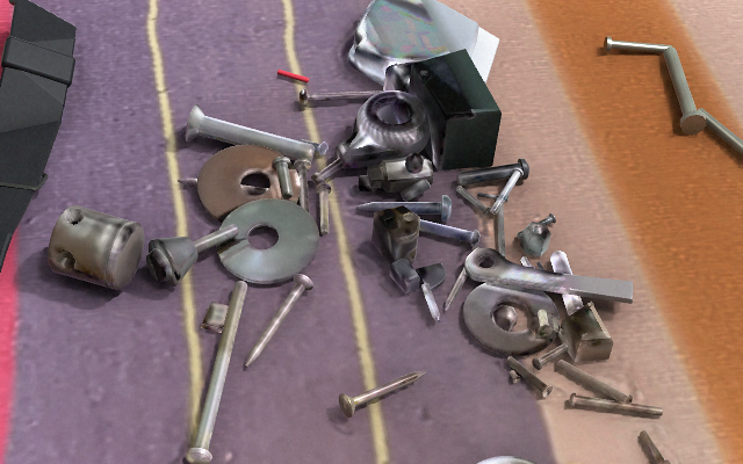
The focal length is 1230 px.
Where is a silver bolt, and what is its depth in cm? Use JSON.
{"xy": [233, 137], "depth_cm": 36.4}
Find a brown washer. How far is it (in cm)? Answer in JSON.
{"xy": [219, 174], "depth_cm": 35.4}
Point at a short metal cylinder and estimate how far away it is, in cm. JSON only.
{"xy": [87, 256], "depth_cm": 31.7}
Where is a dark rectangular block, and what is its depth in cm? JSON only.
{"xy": [468, 108], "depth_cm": 35.5}
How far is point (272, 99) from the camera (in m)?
0.39
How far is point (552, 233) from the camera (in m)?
0.35
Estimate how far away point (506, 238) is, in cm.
35.1
